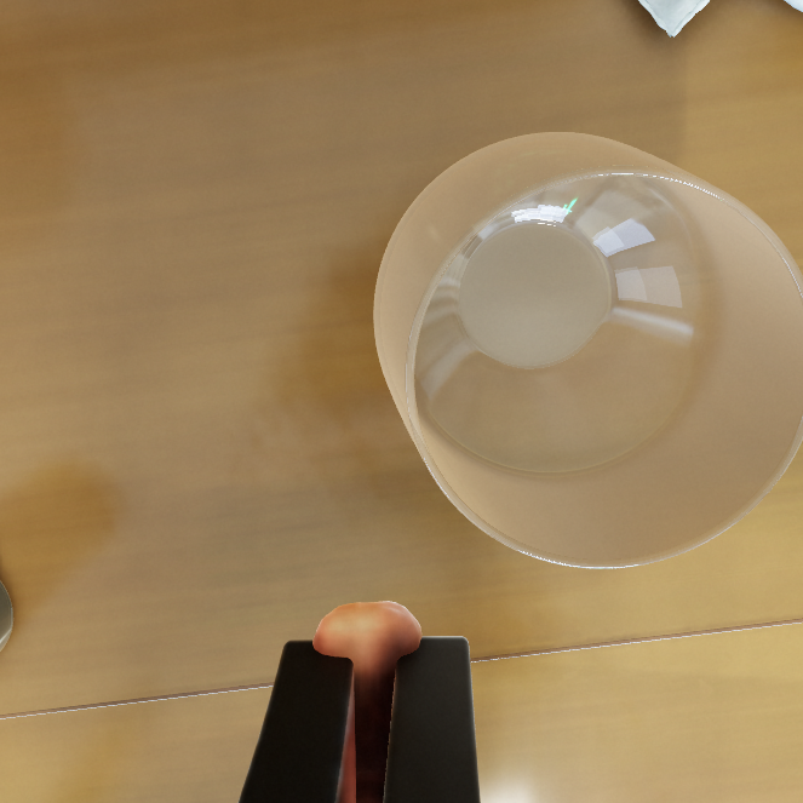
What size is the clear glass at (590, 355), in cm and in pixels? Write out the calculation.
Actual size ≈ 8.9 cm
Edges: (385, 252), (794, 457)
Size in the image = √((794 − 385)² + (457 − 252)²) = 457 px
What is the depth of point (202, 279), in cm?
24.0
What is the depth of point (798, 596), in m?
0.261
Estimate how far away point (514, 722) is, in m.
0.273
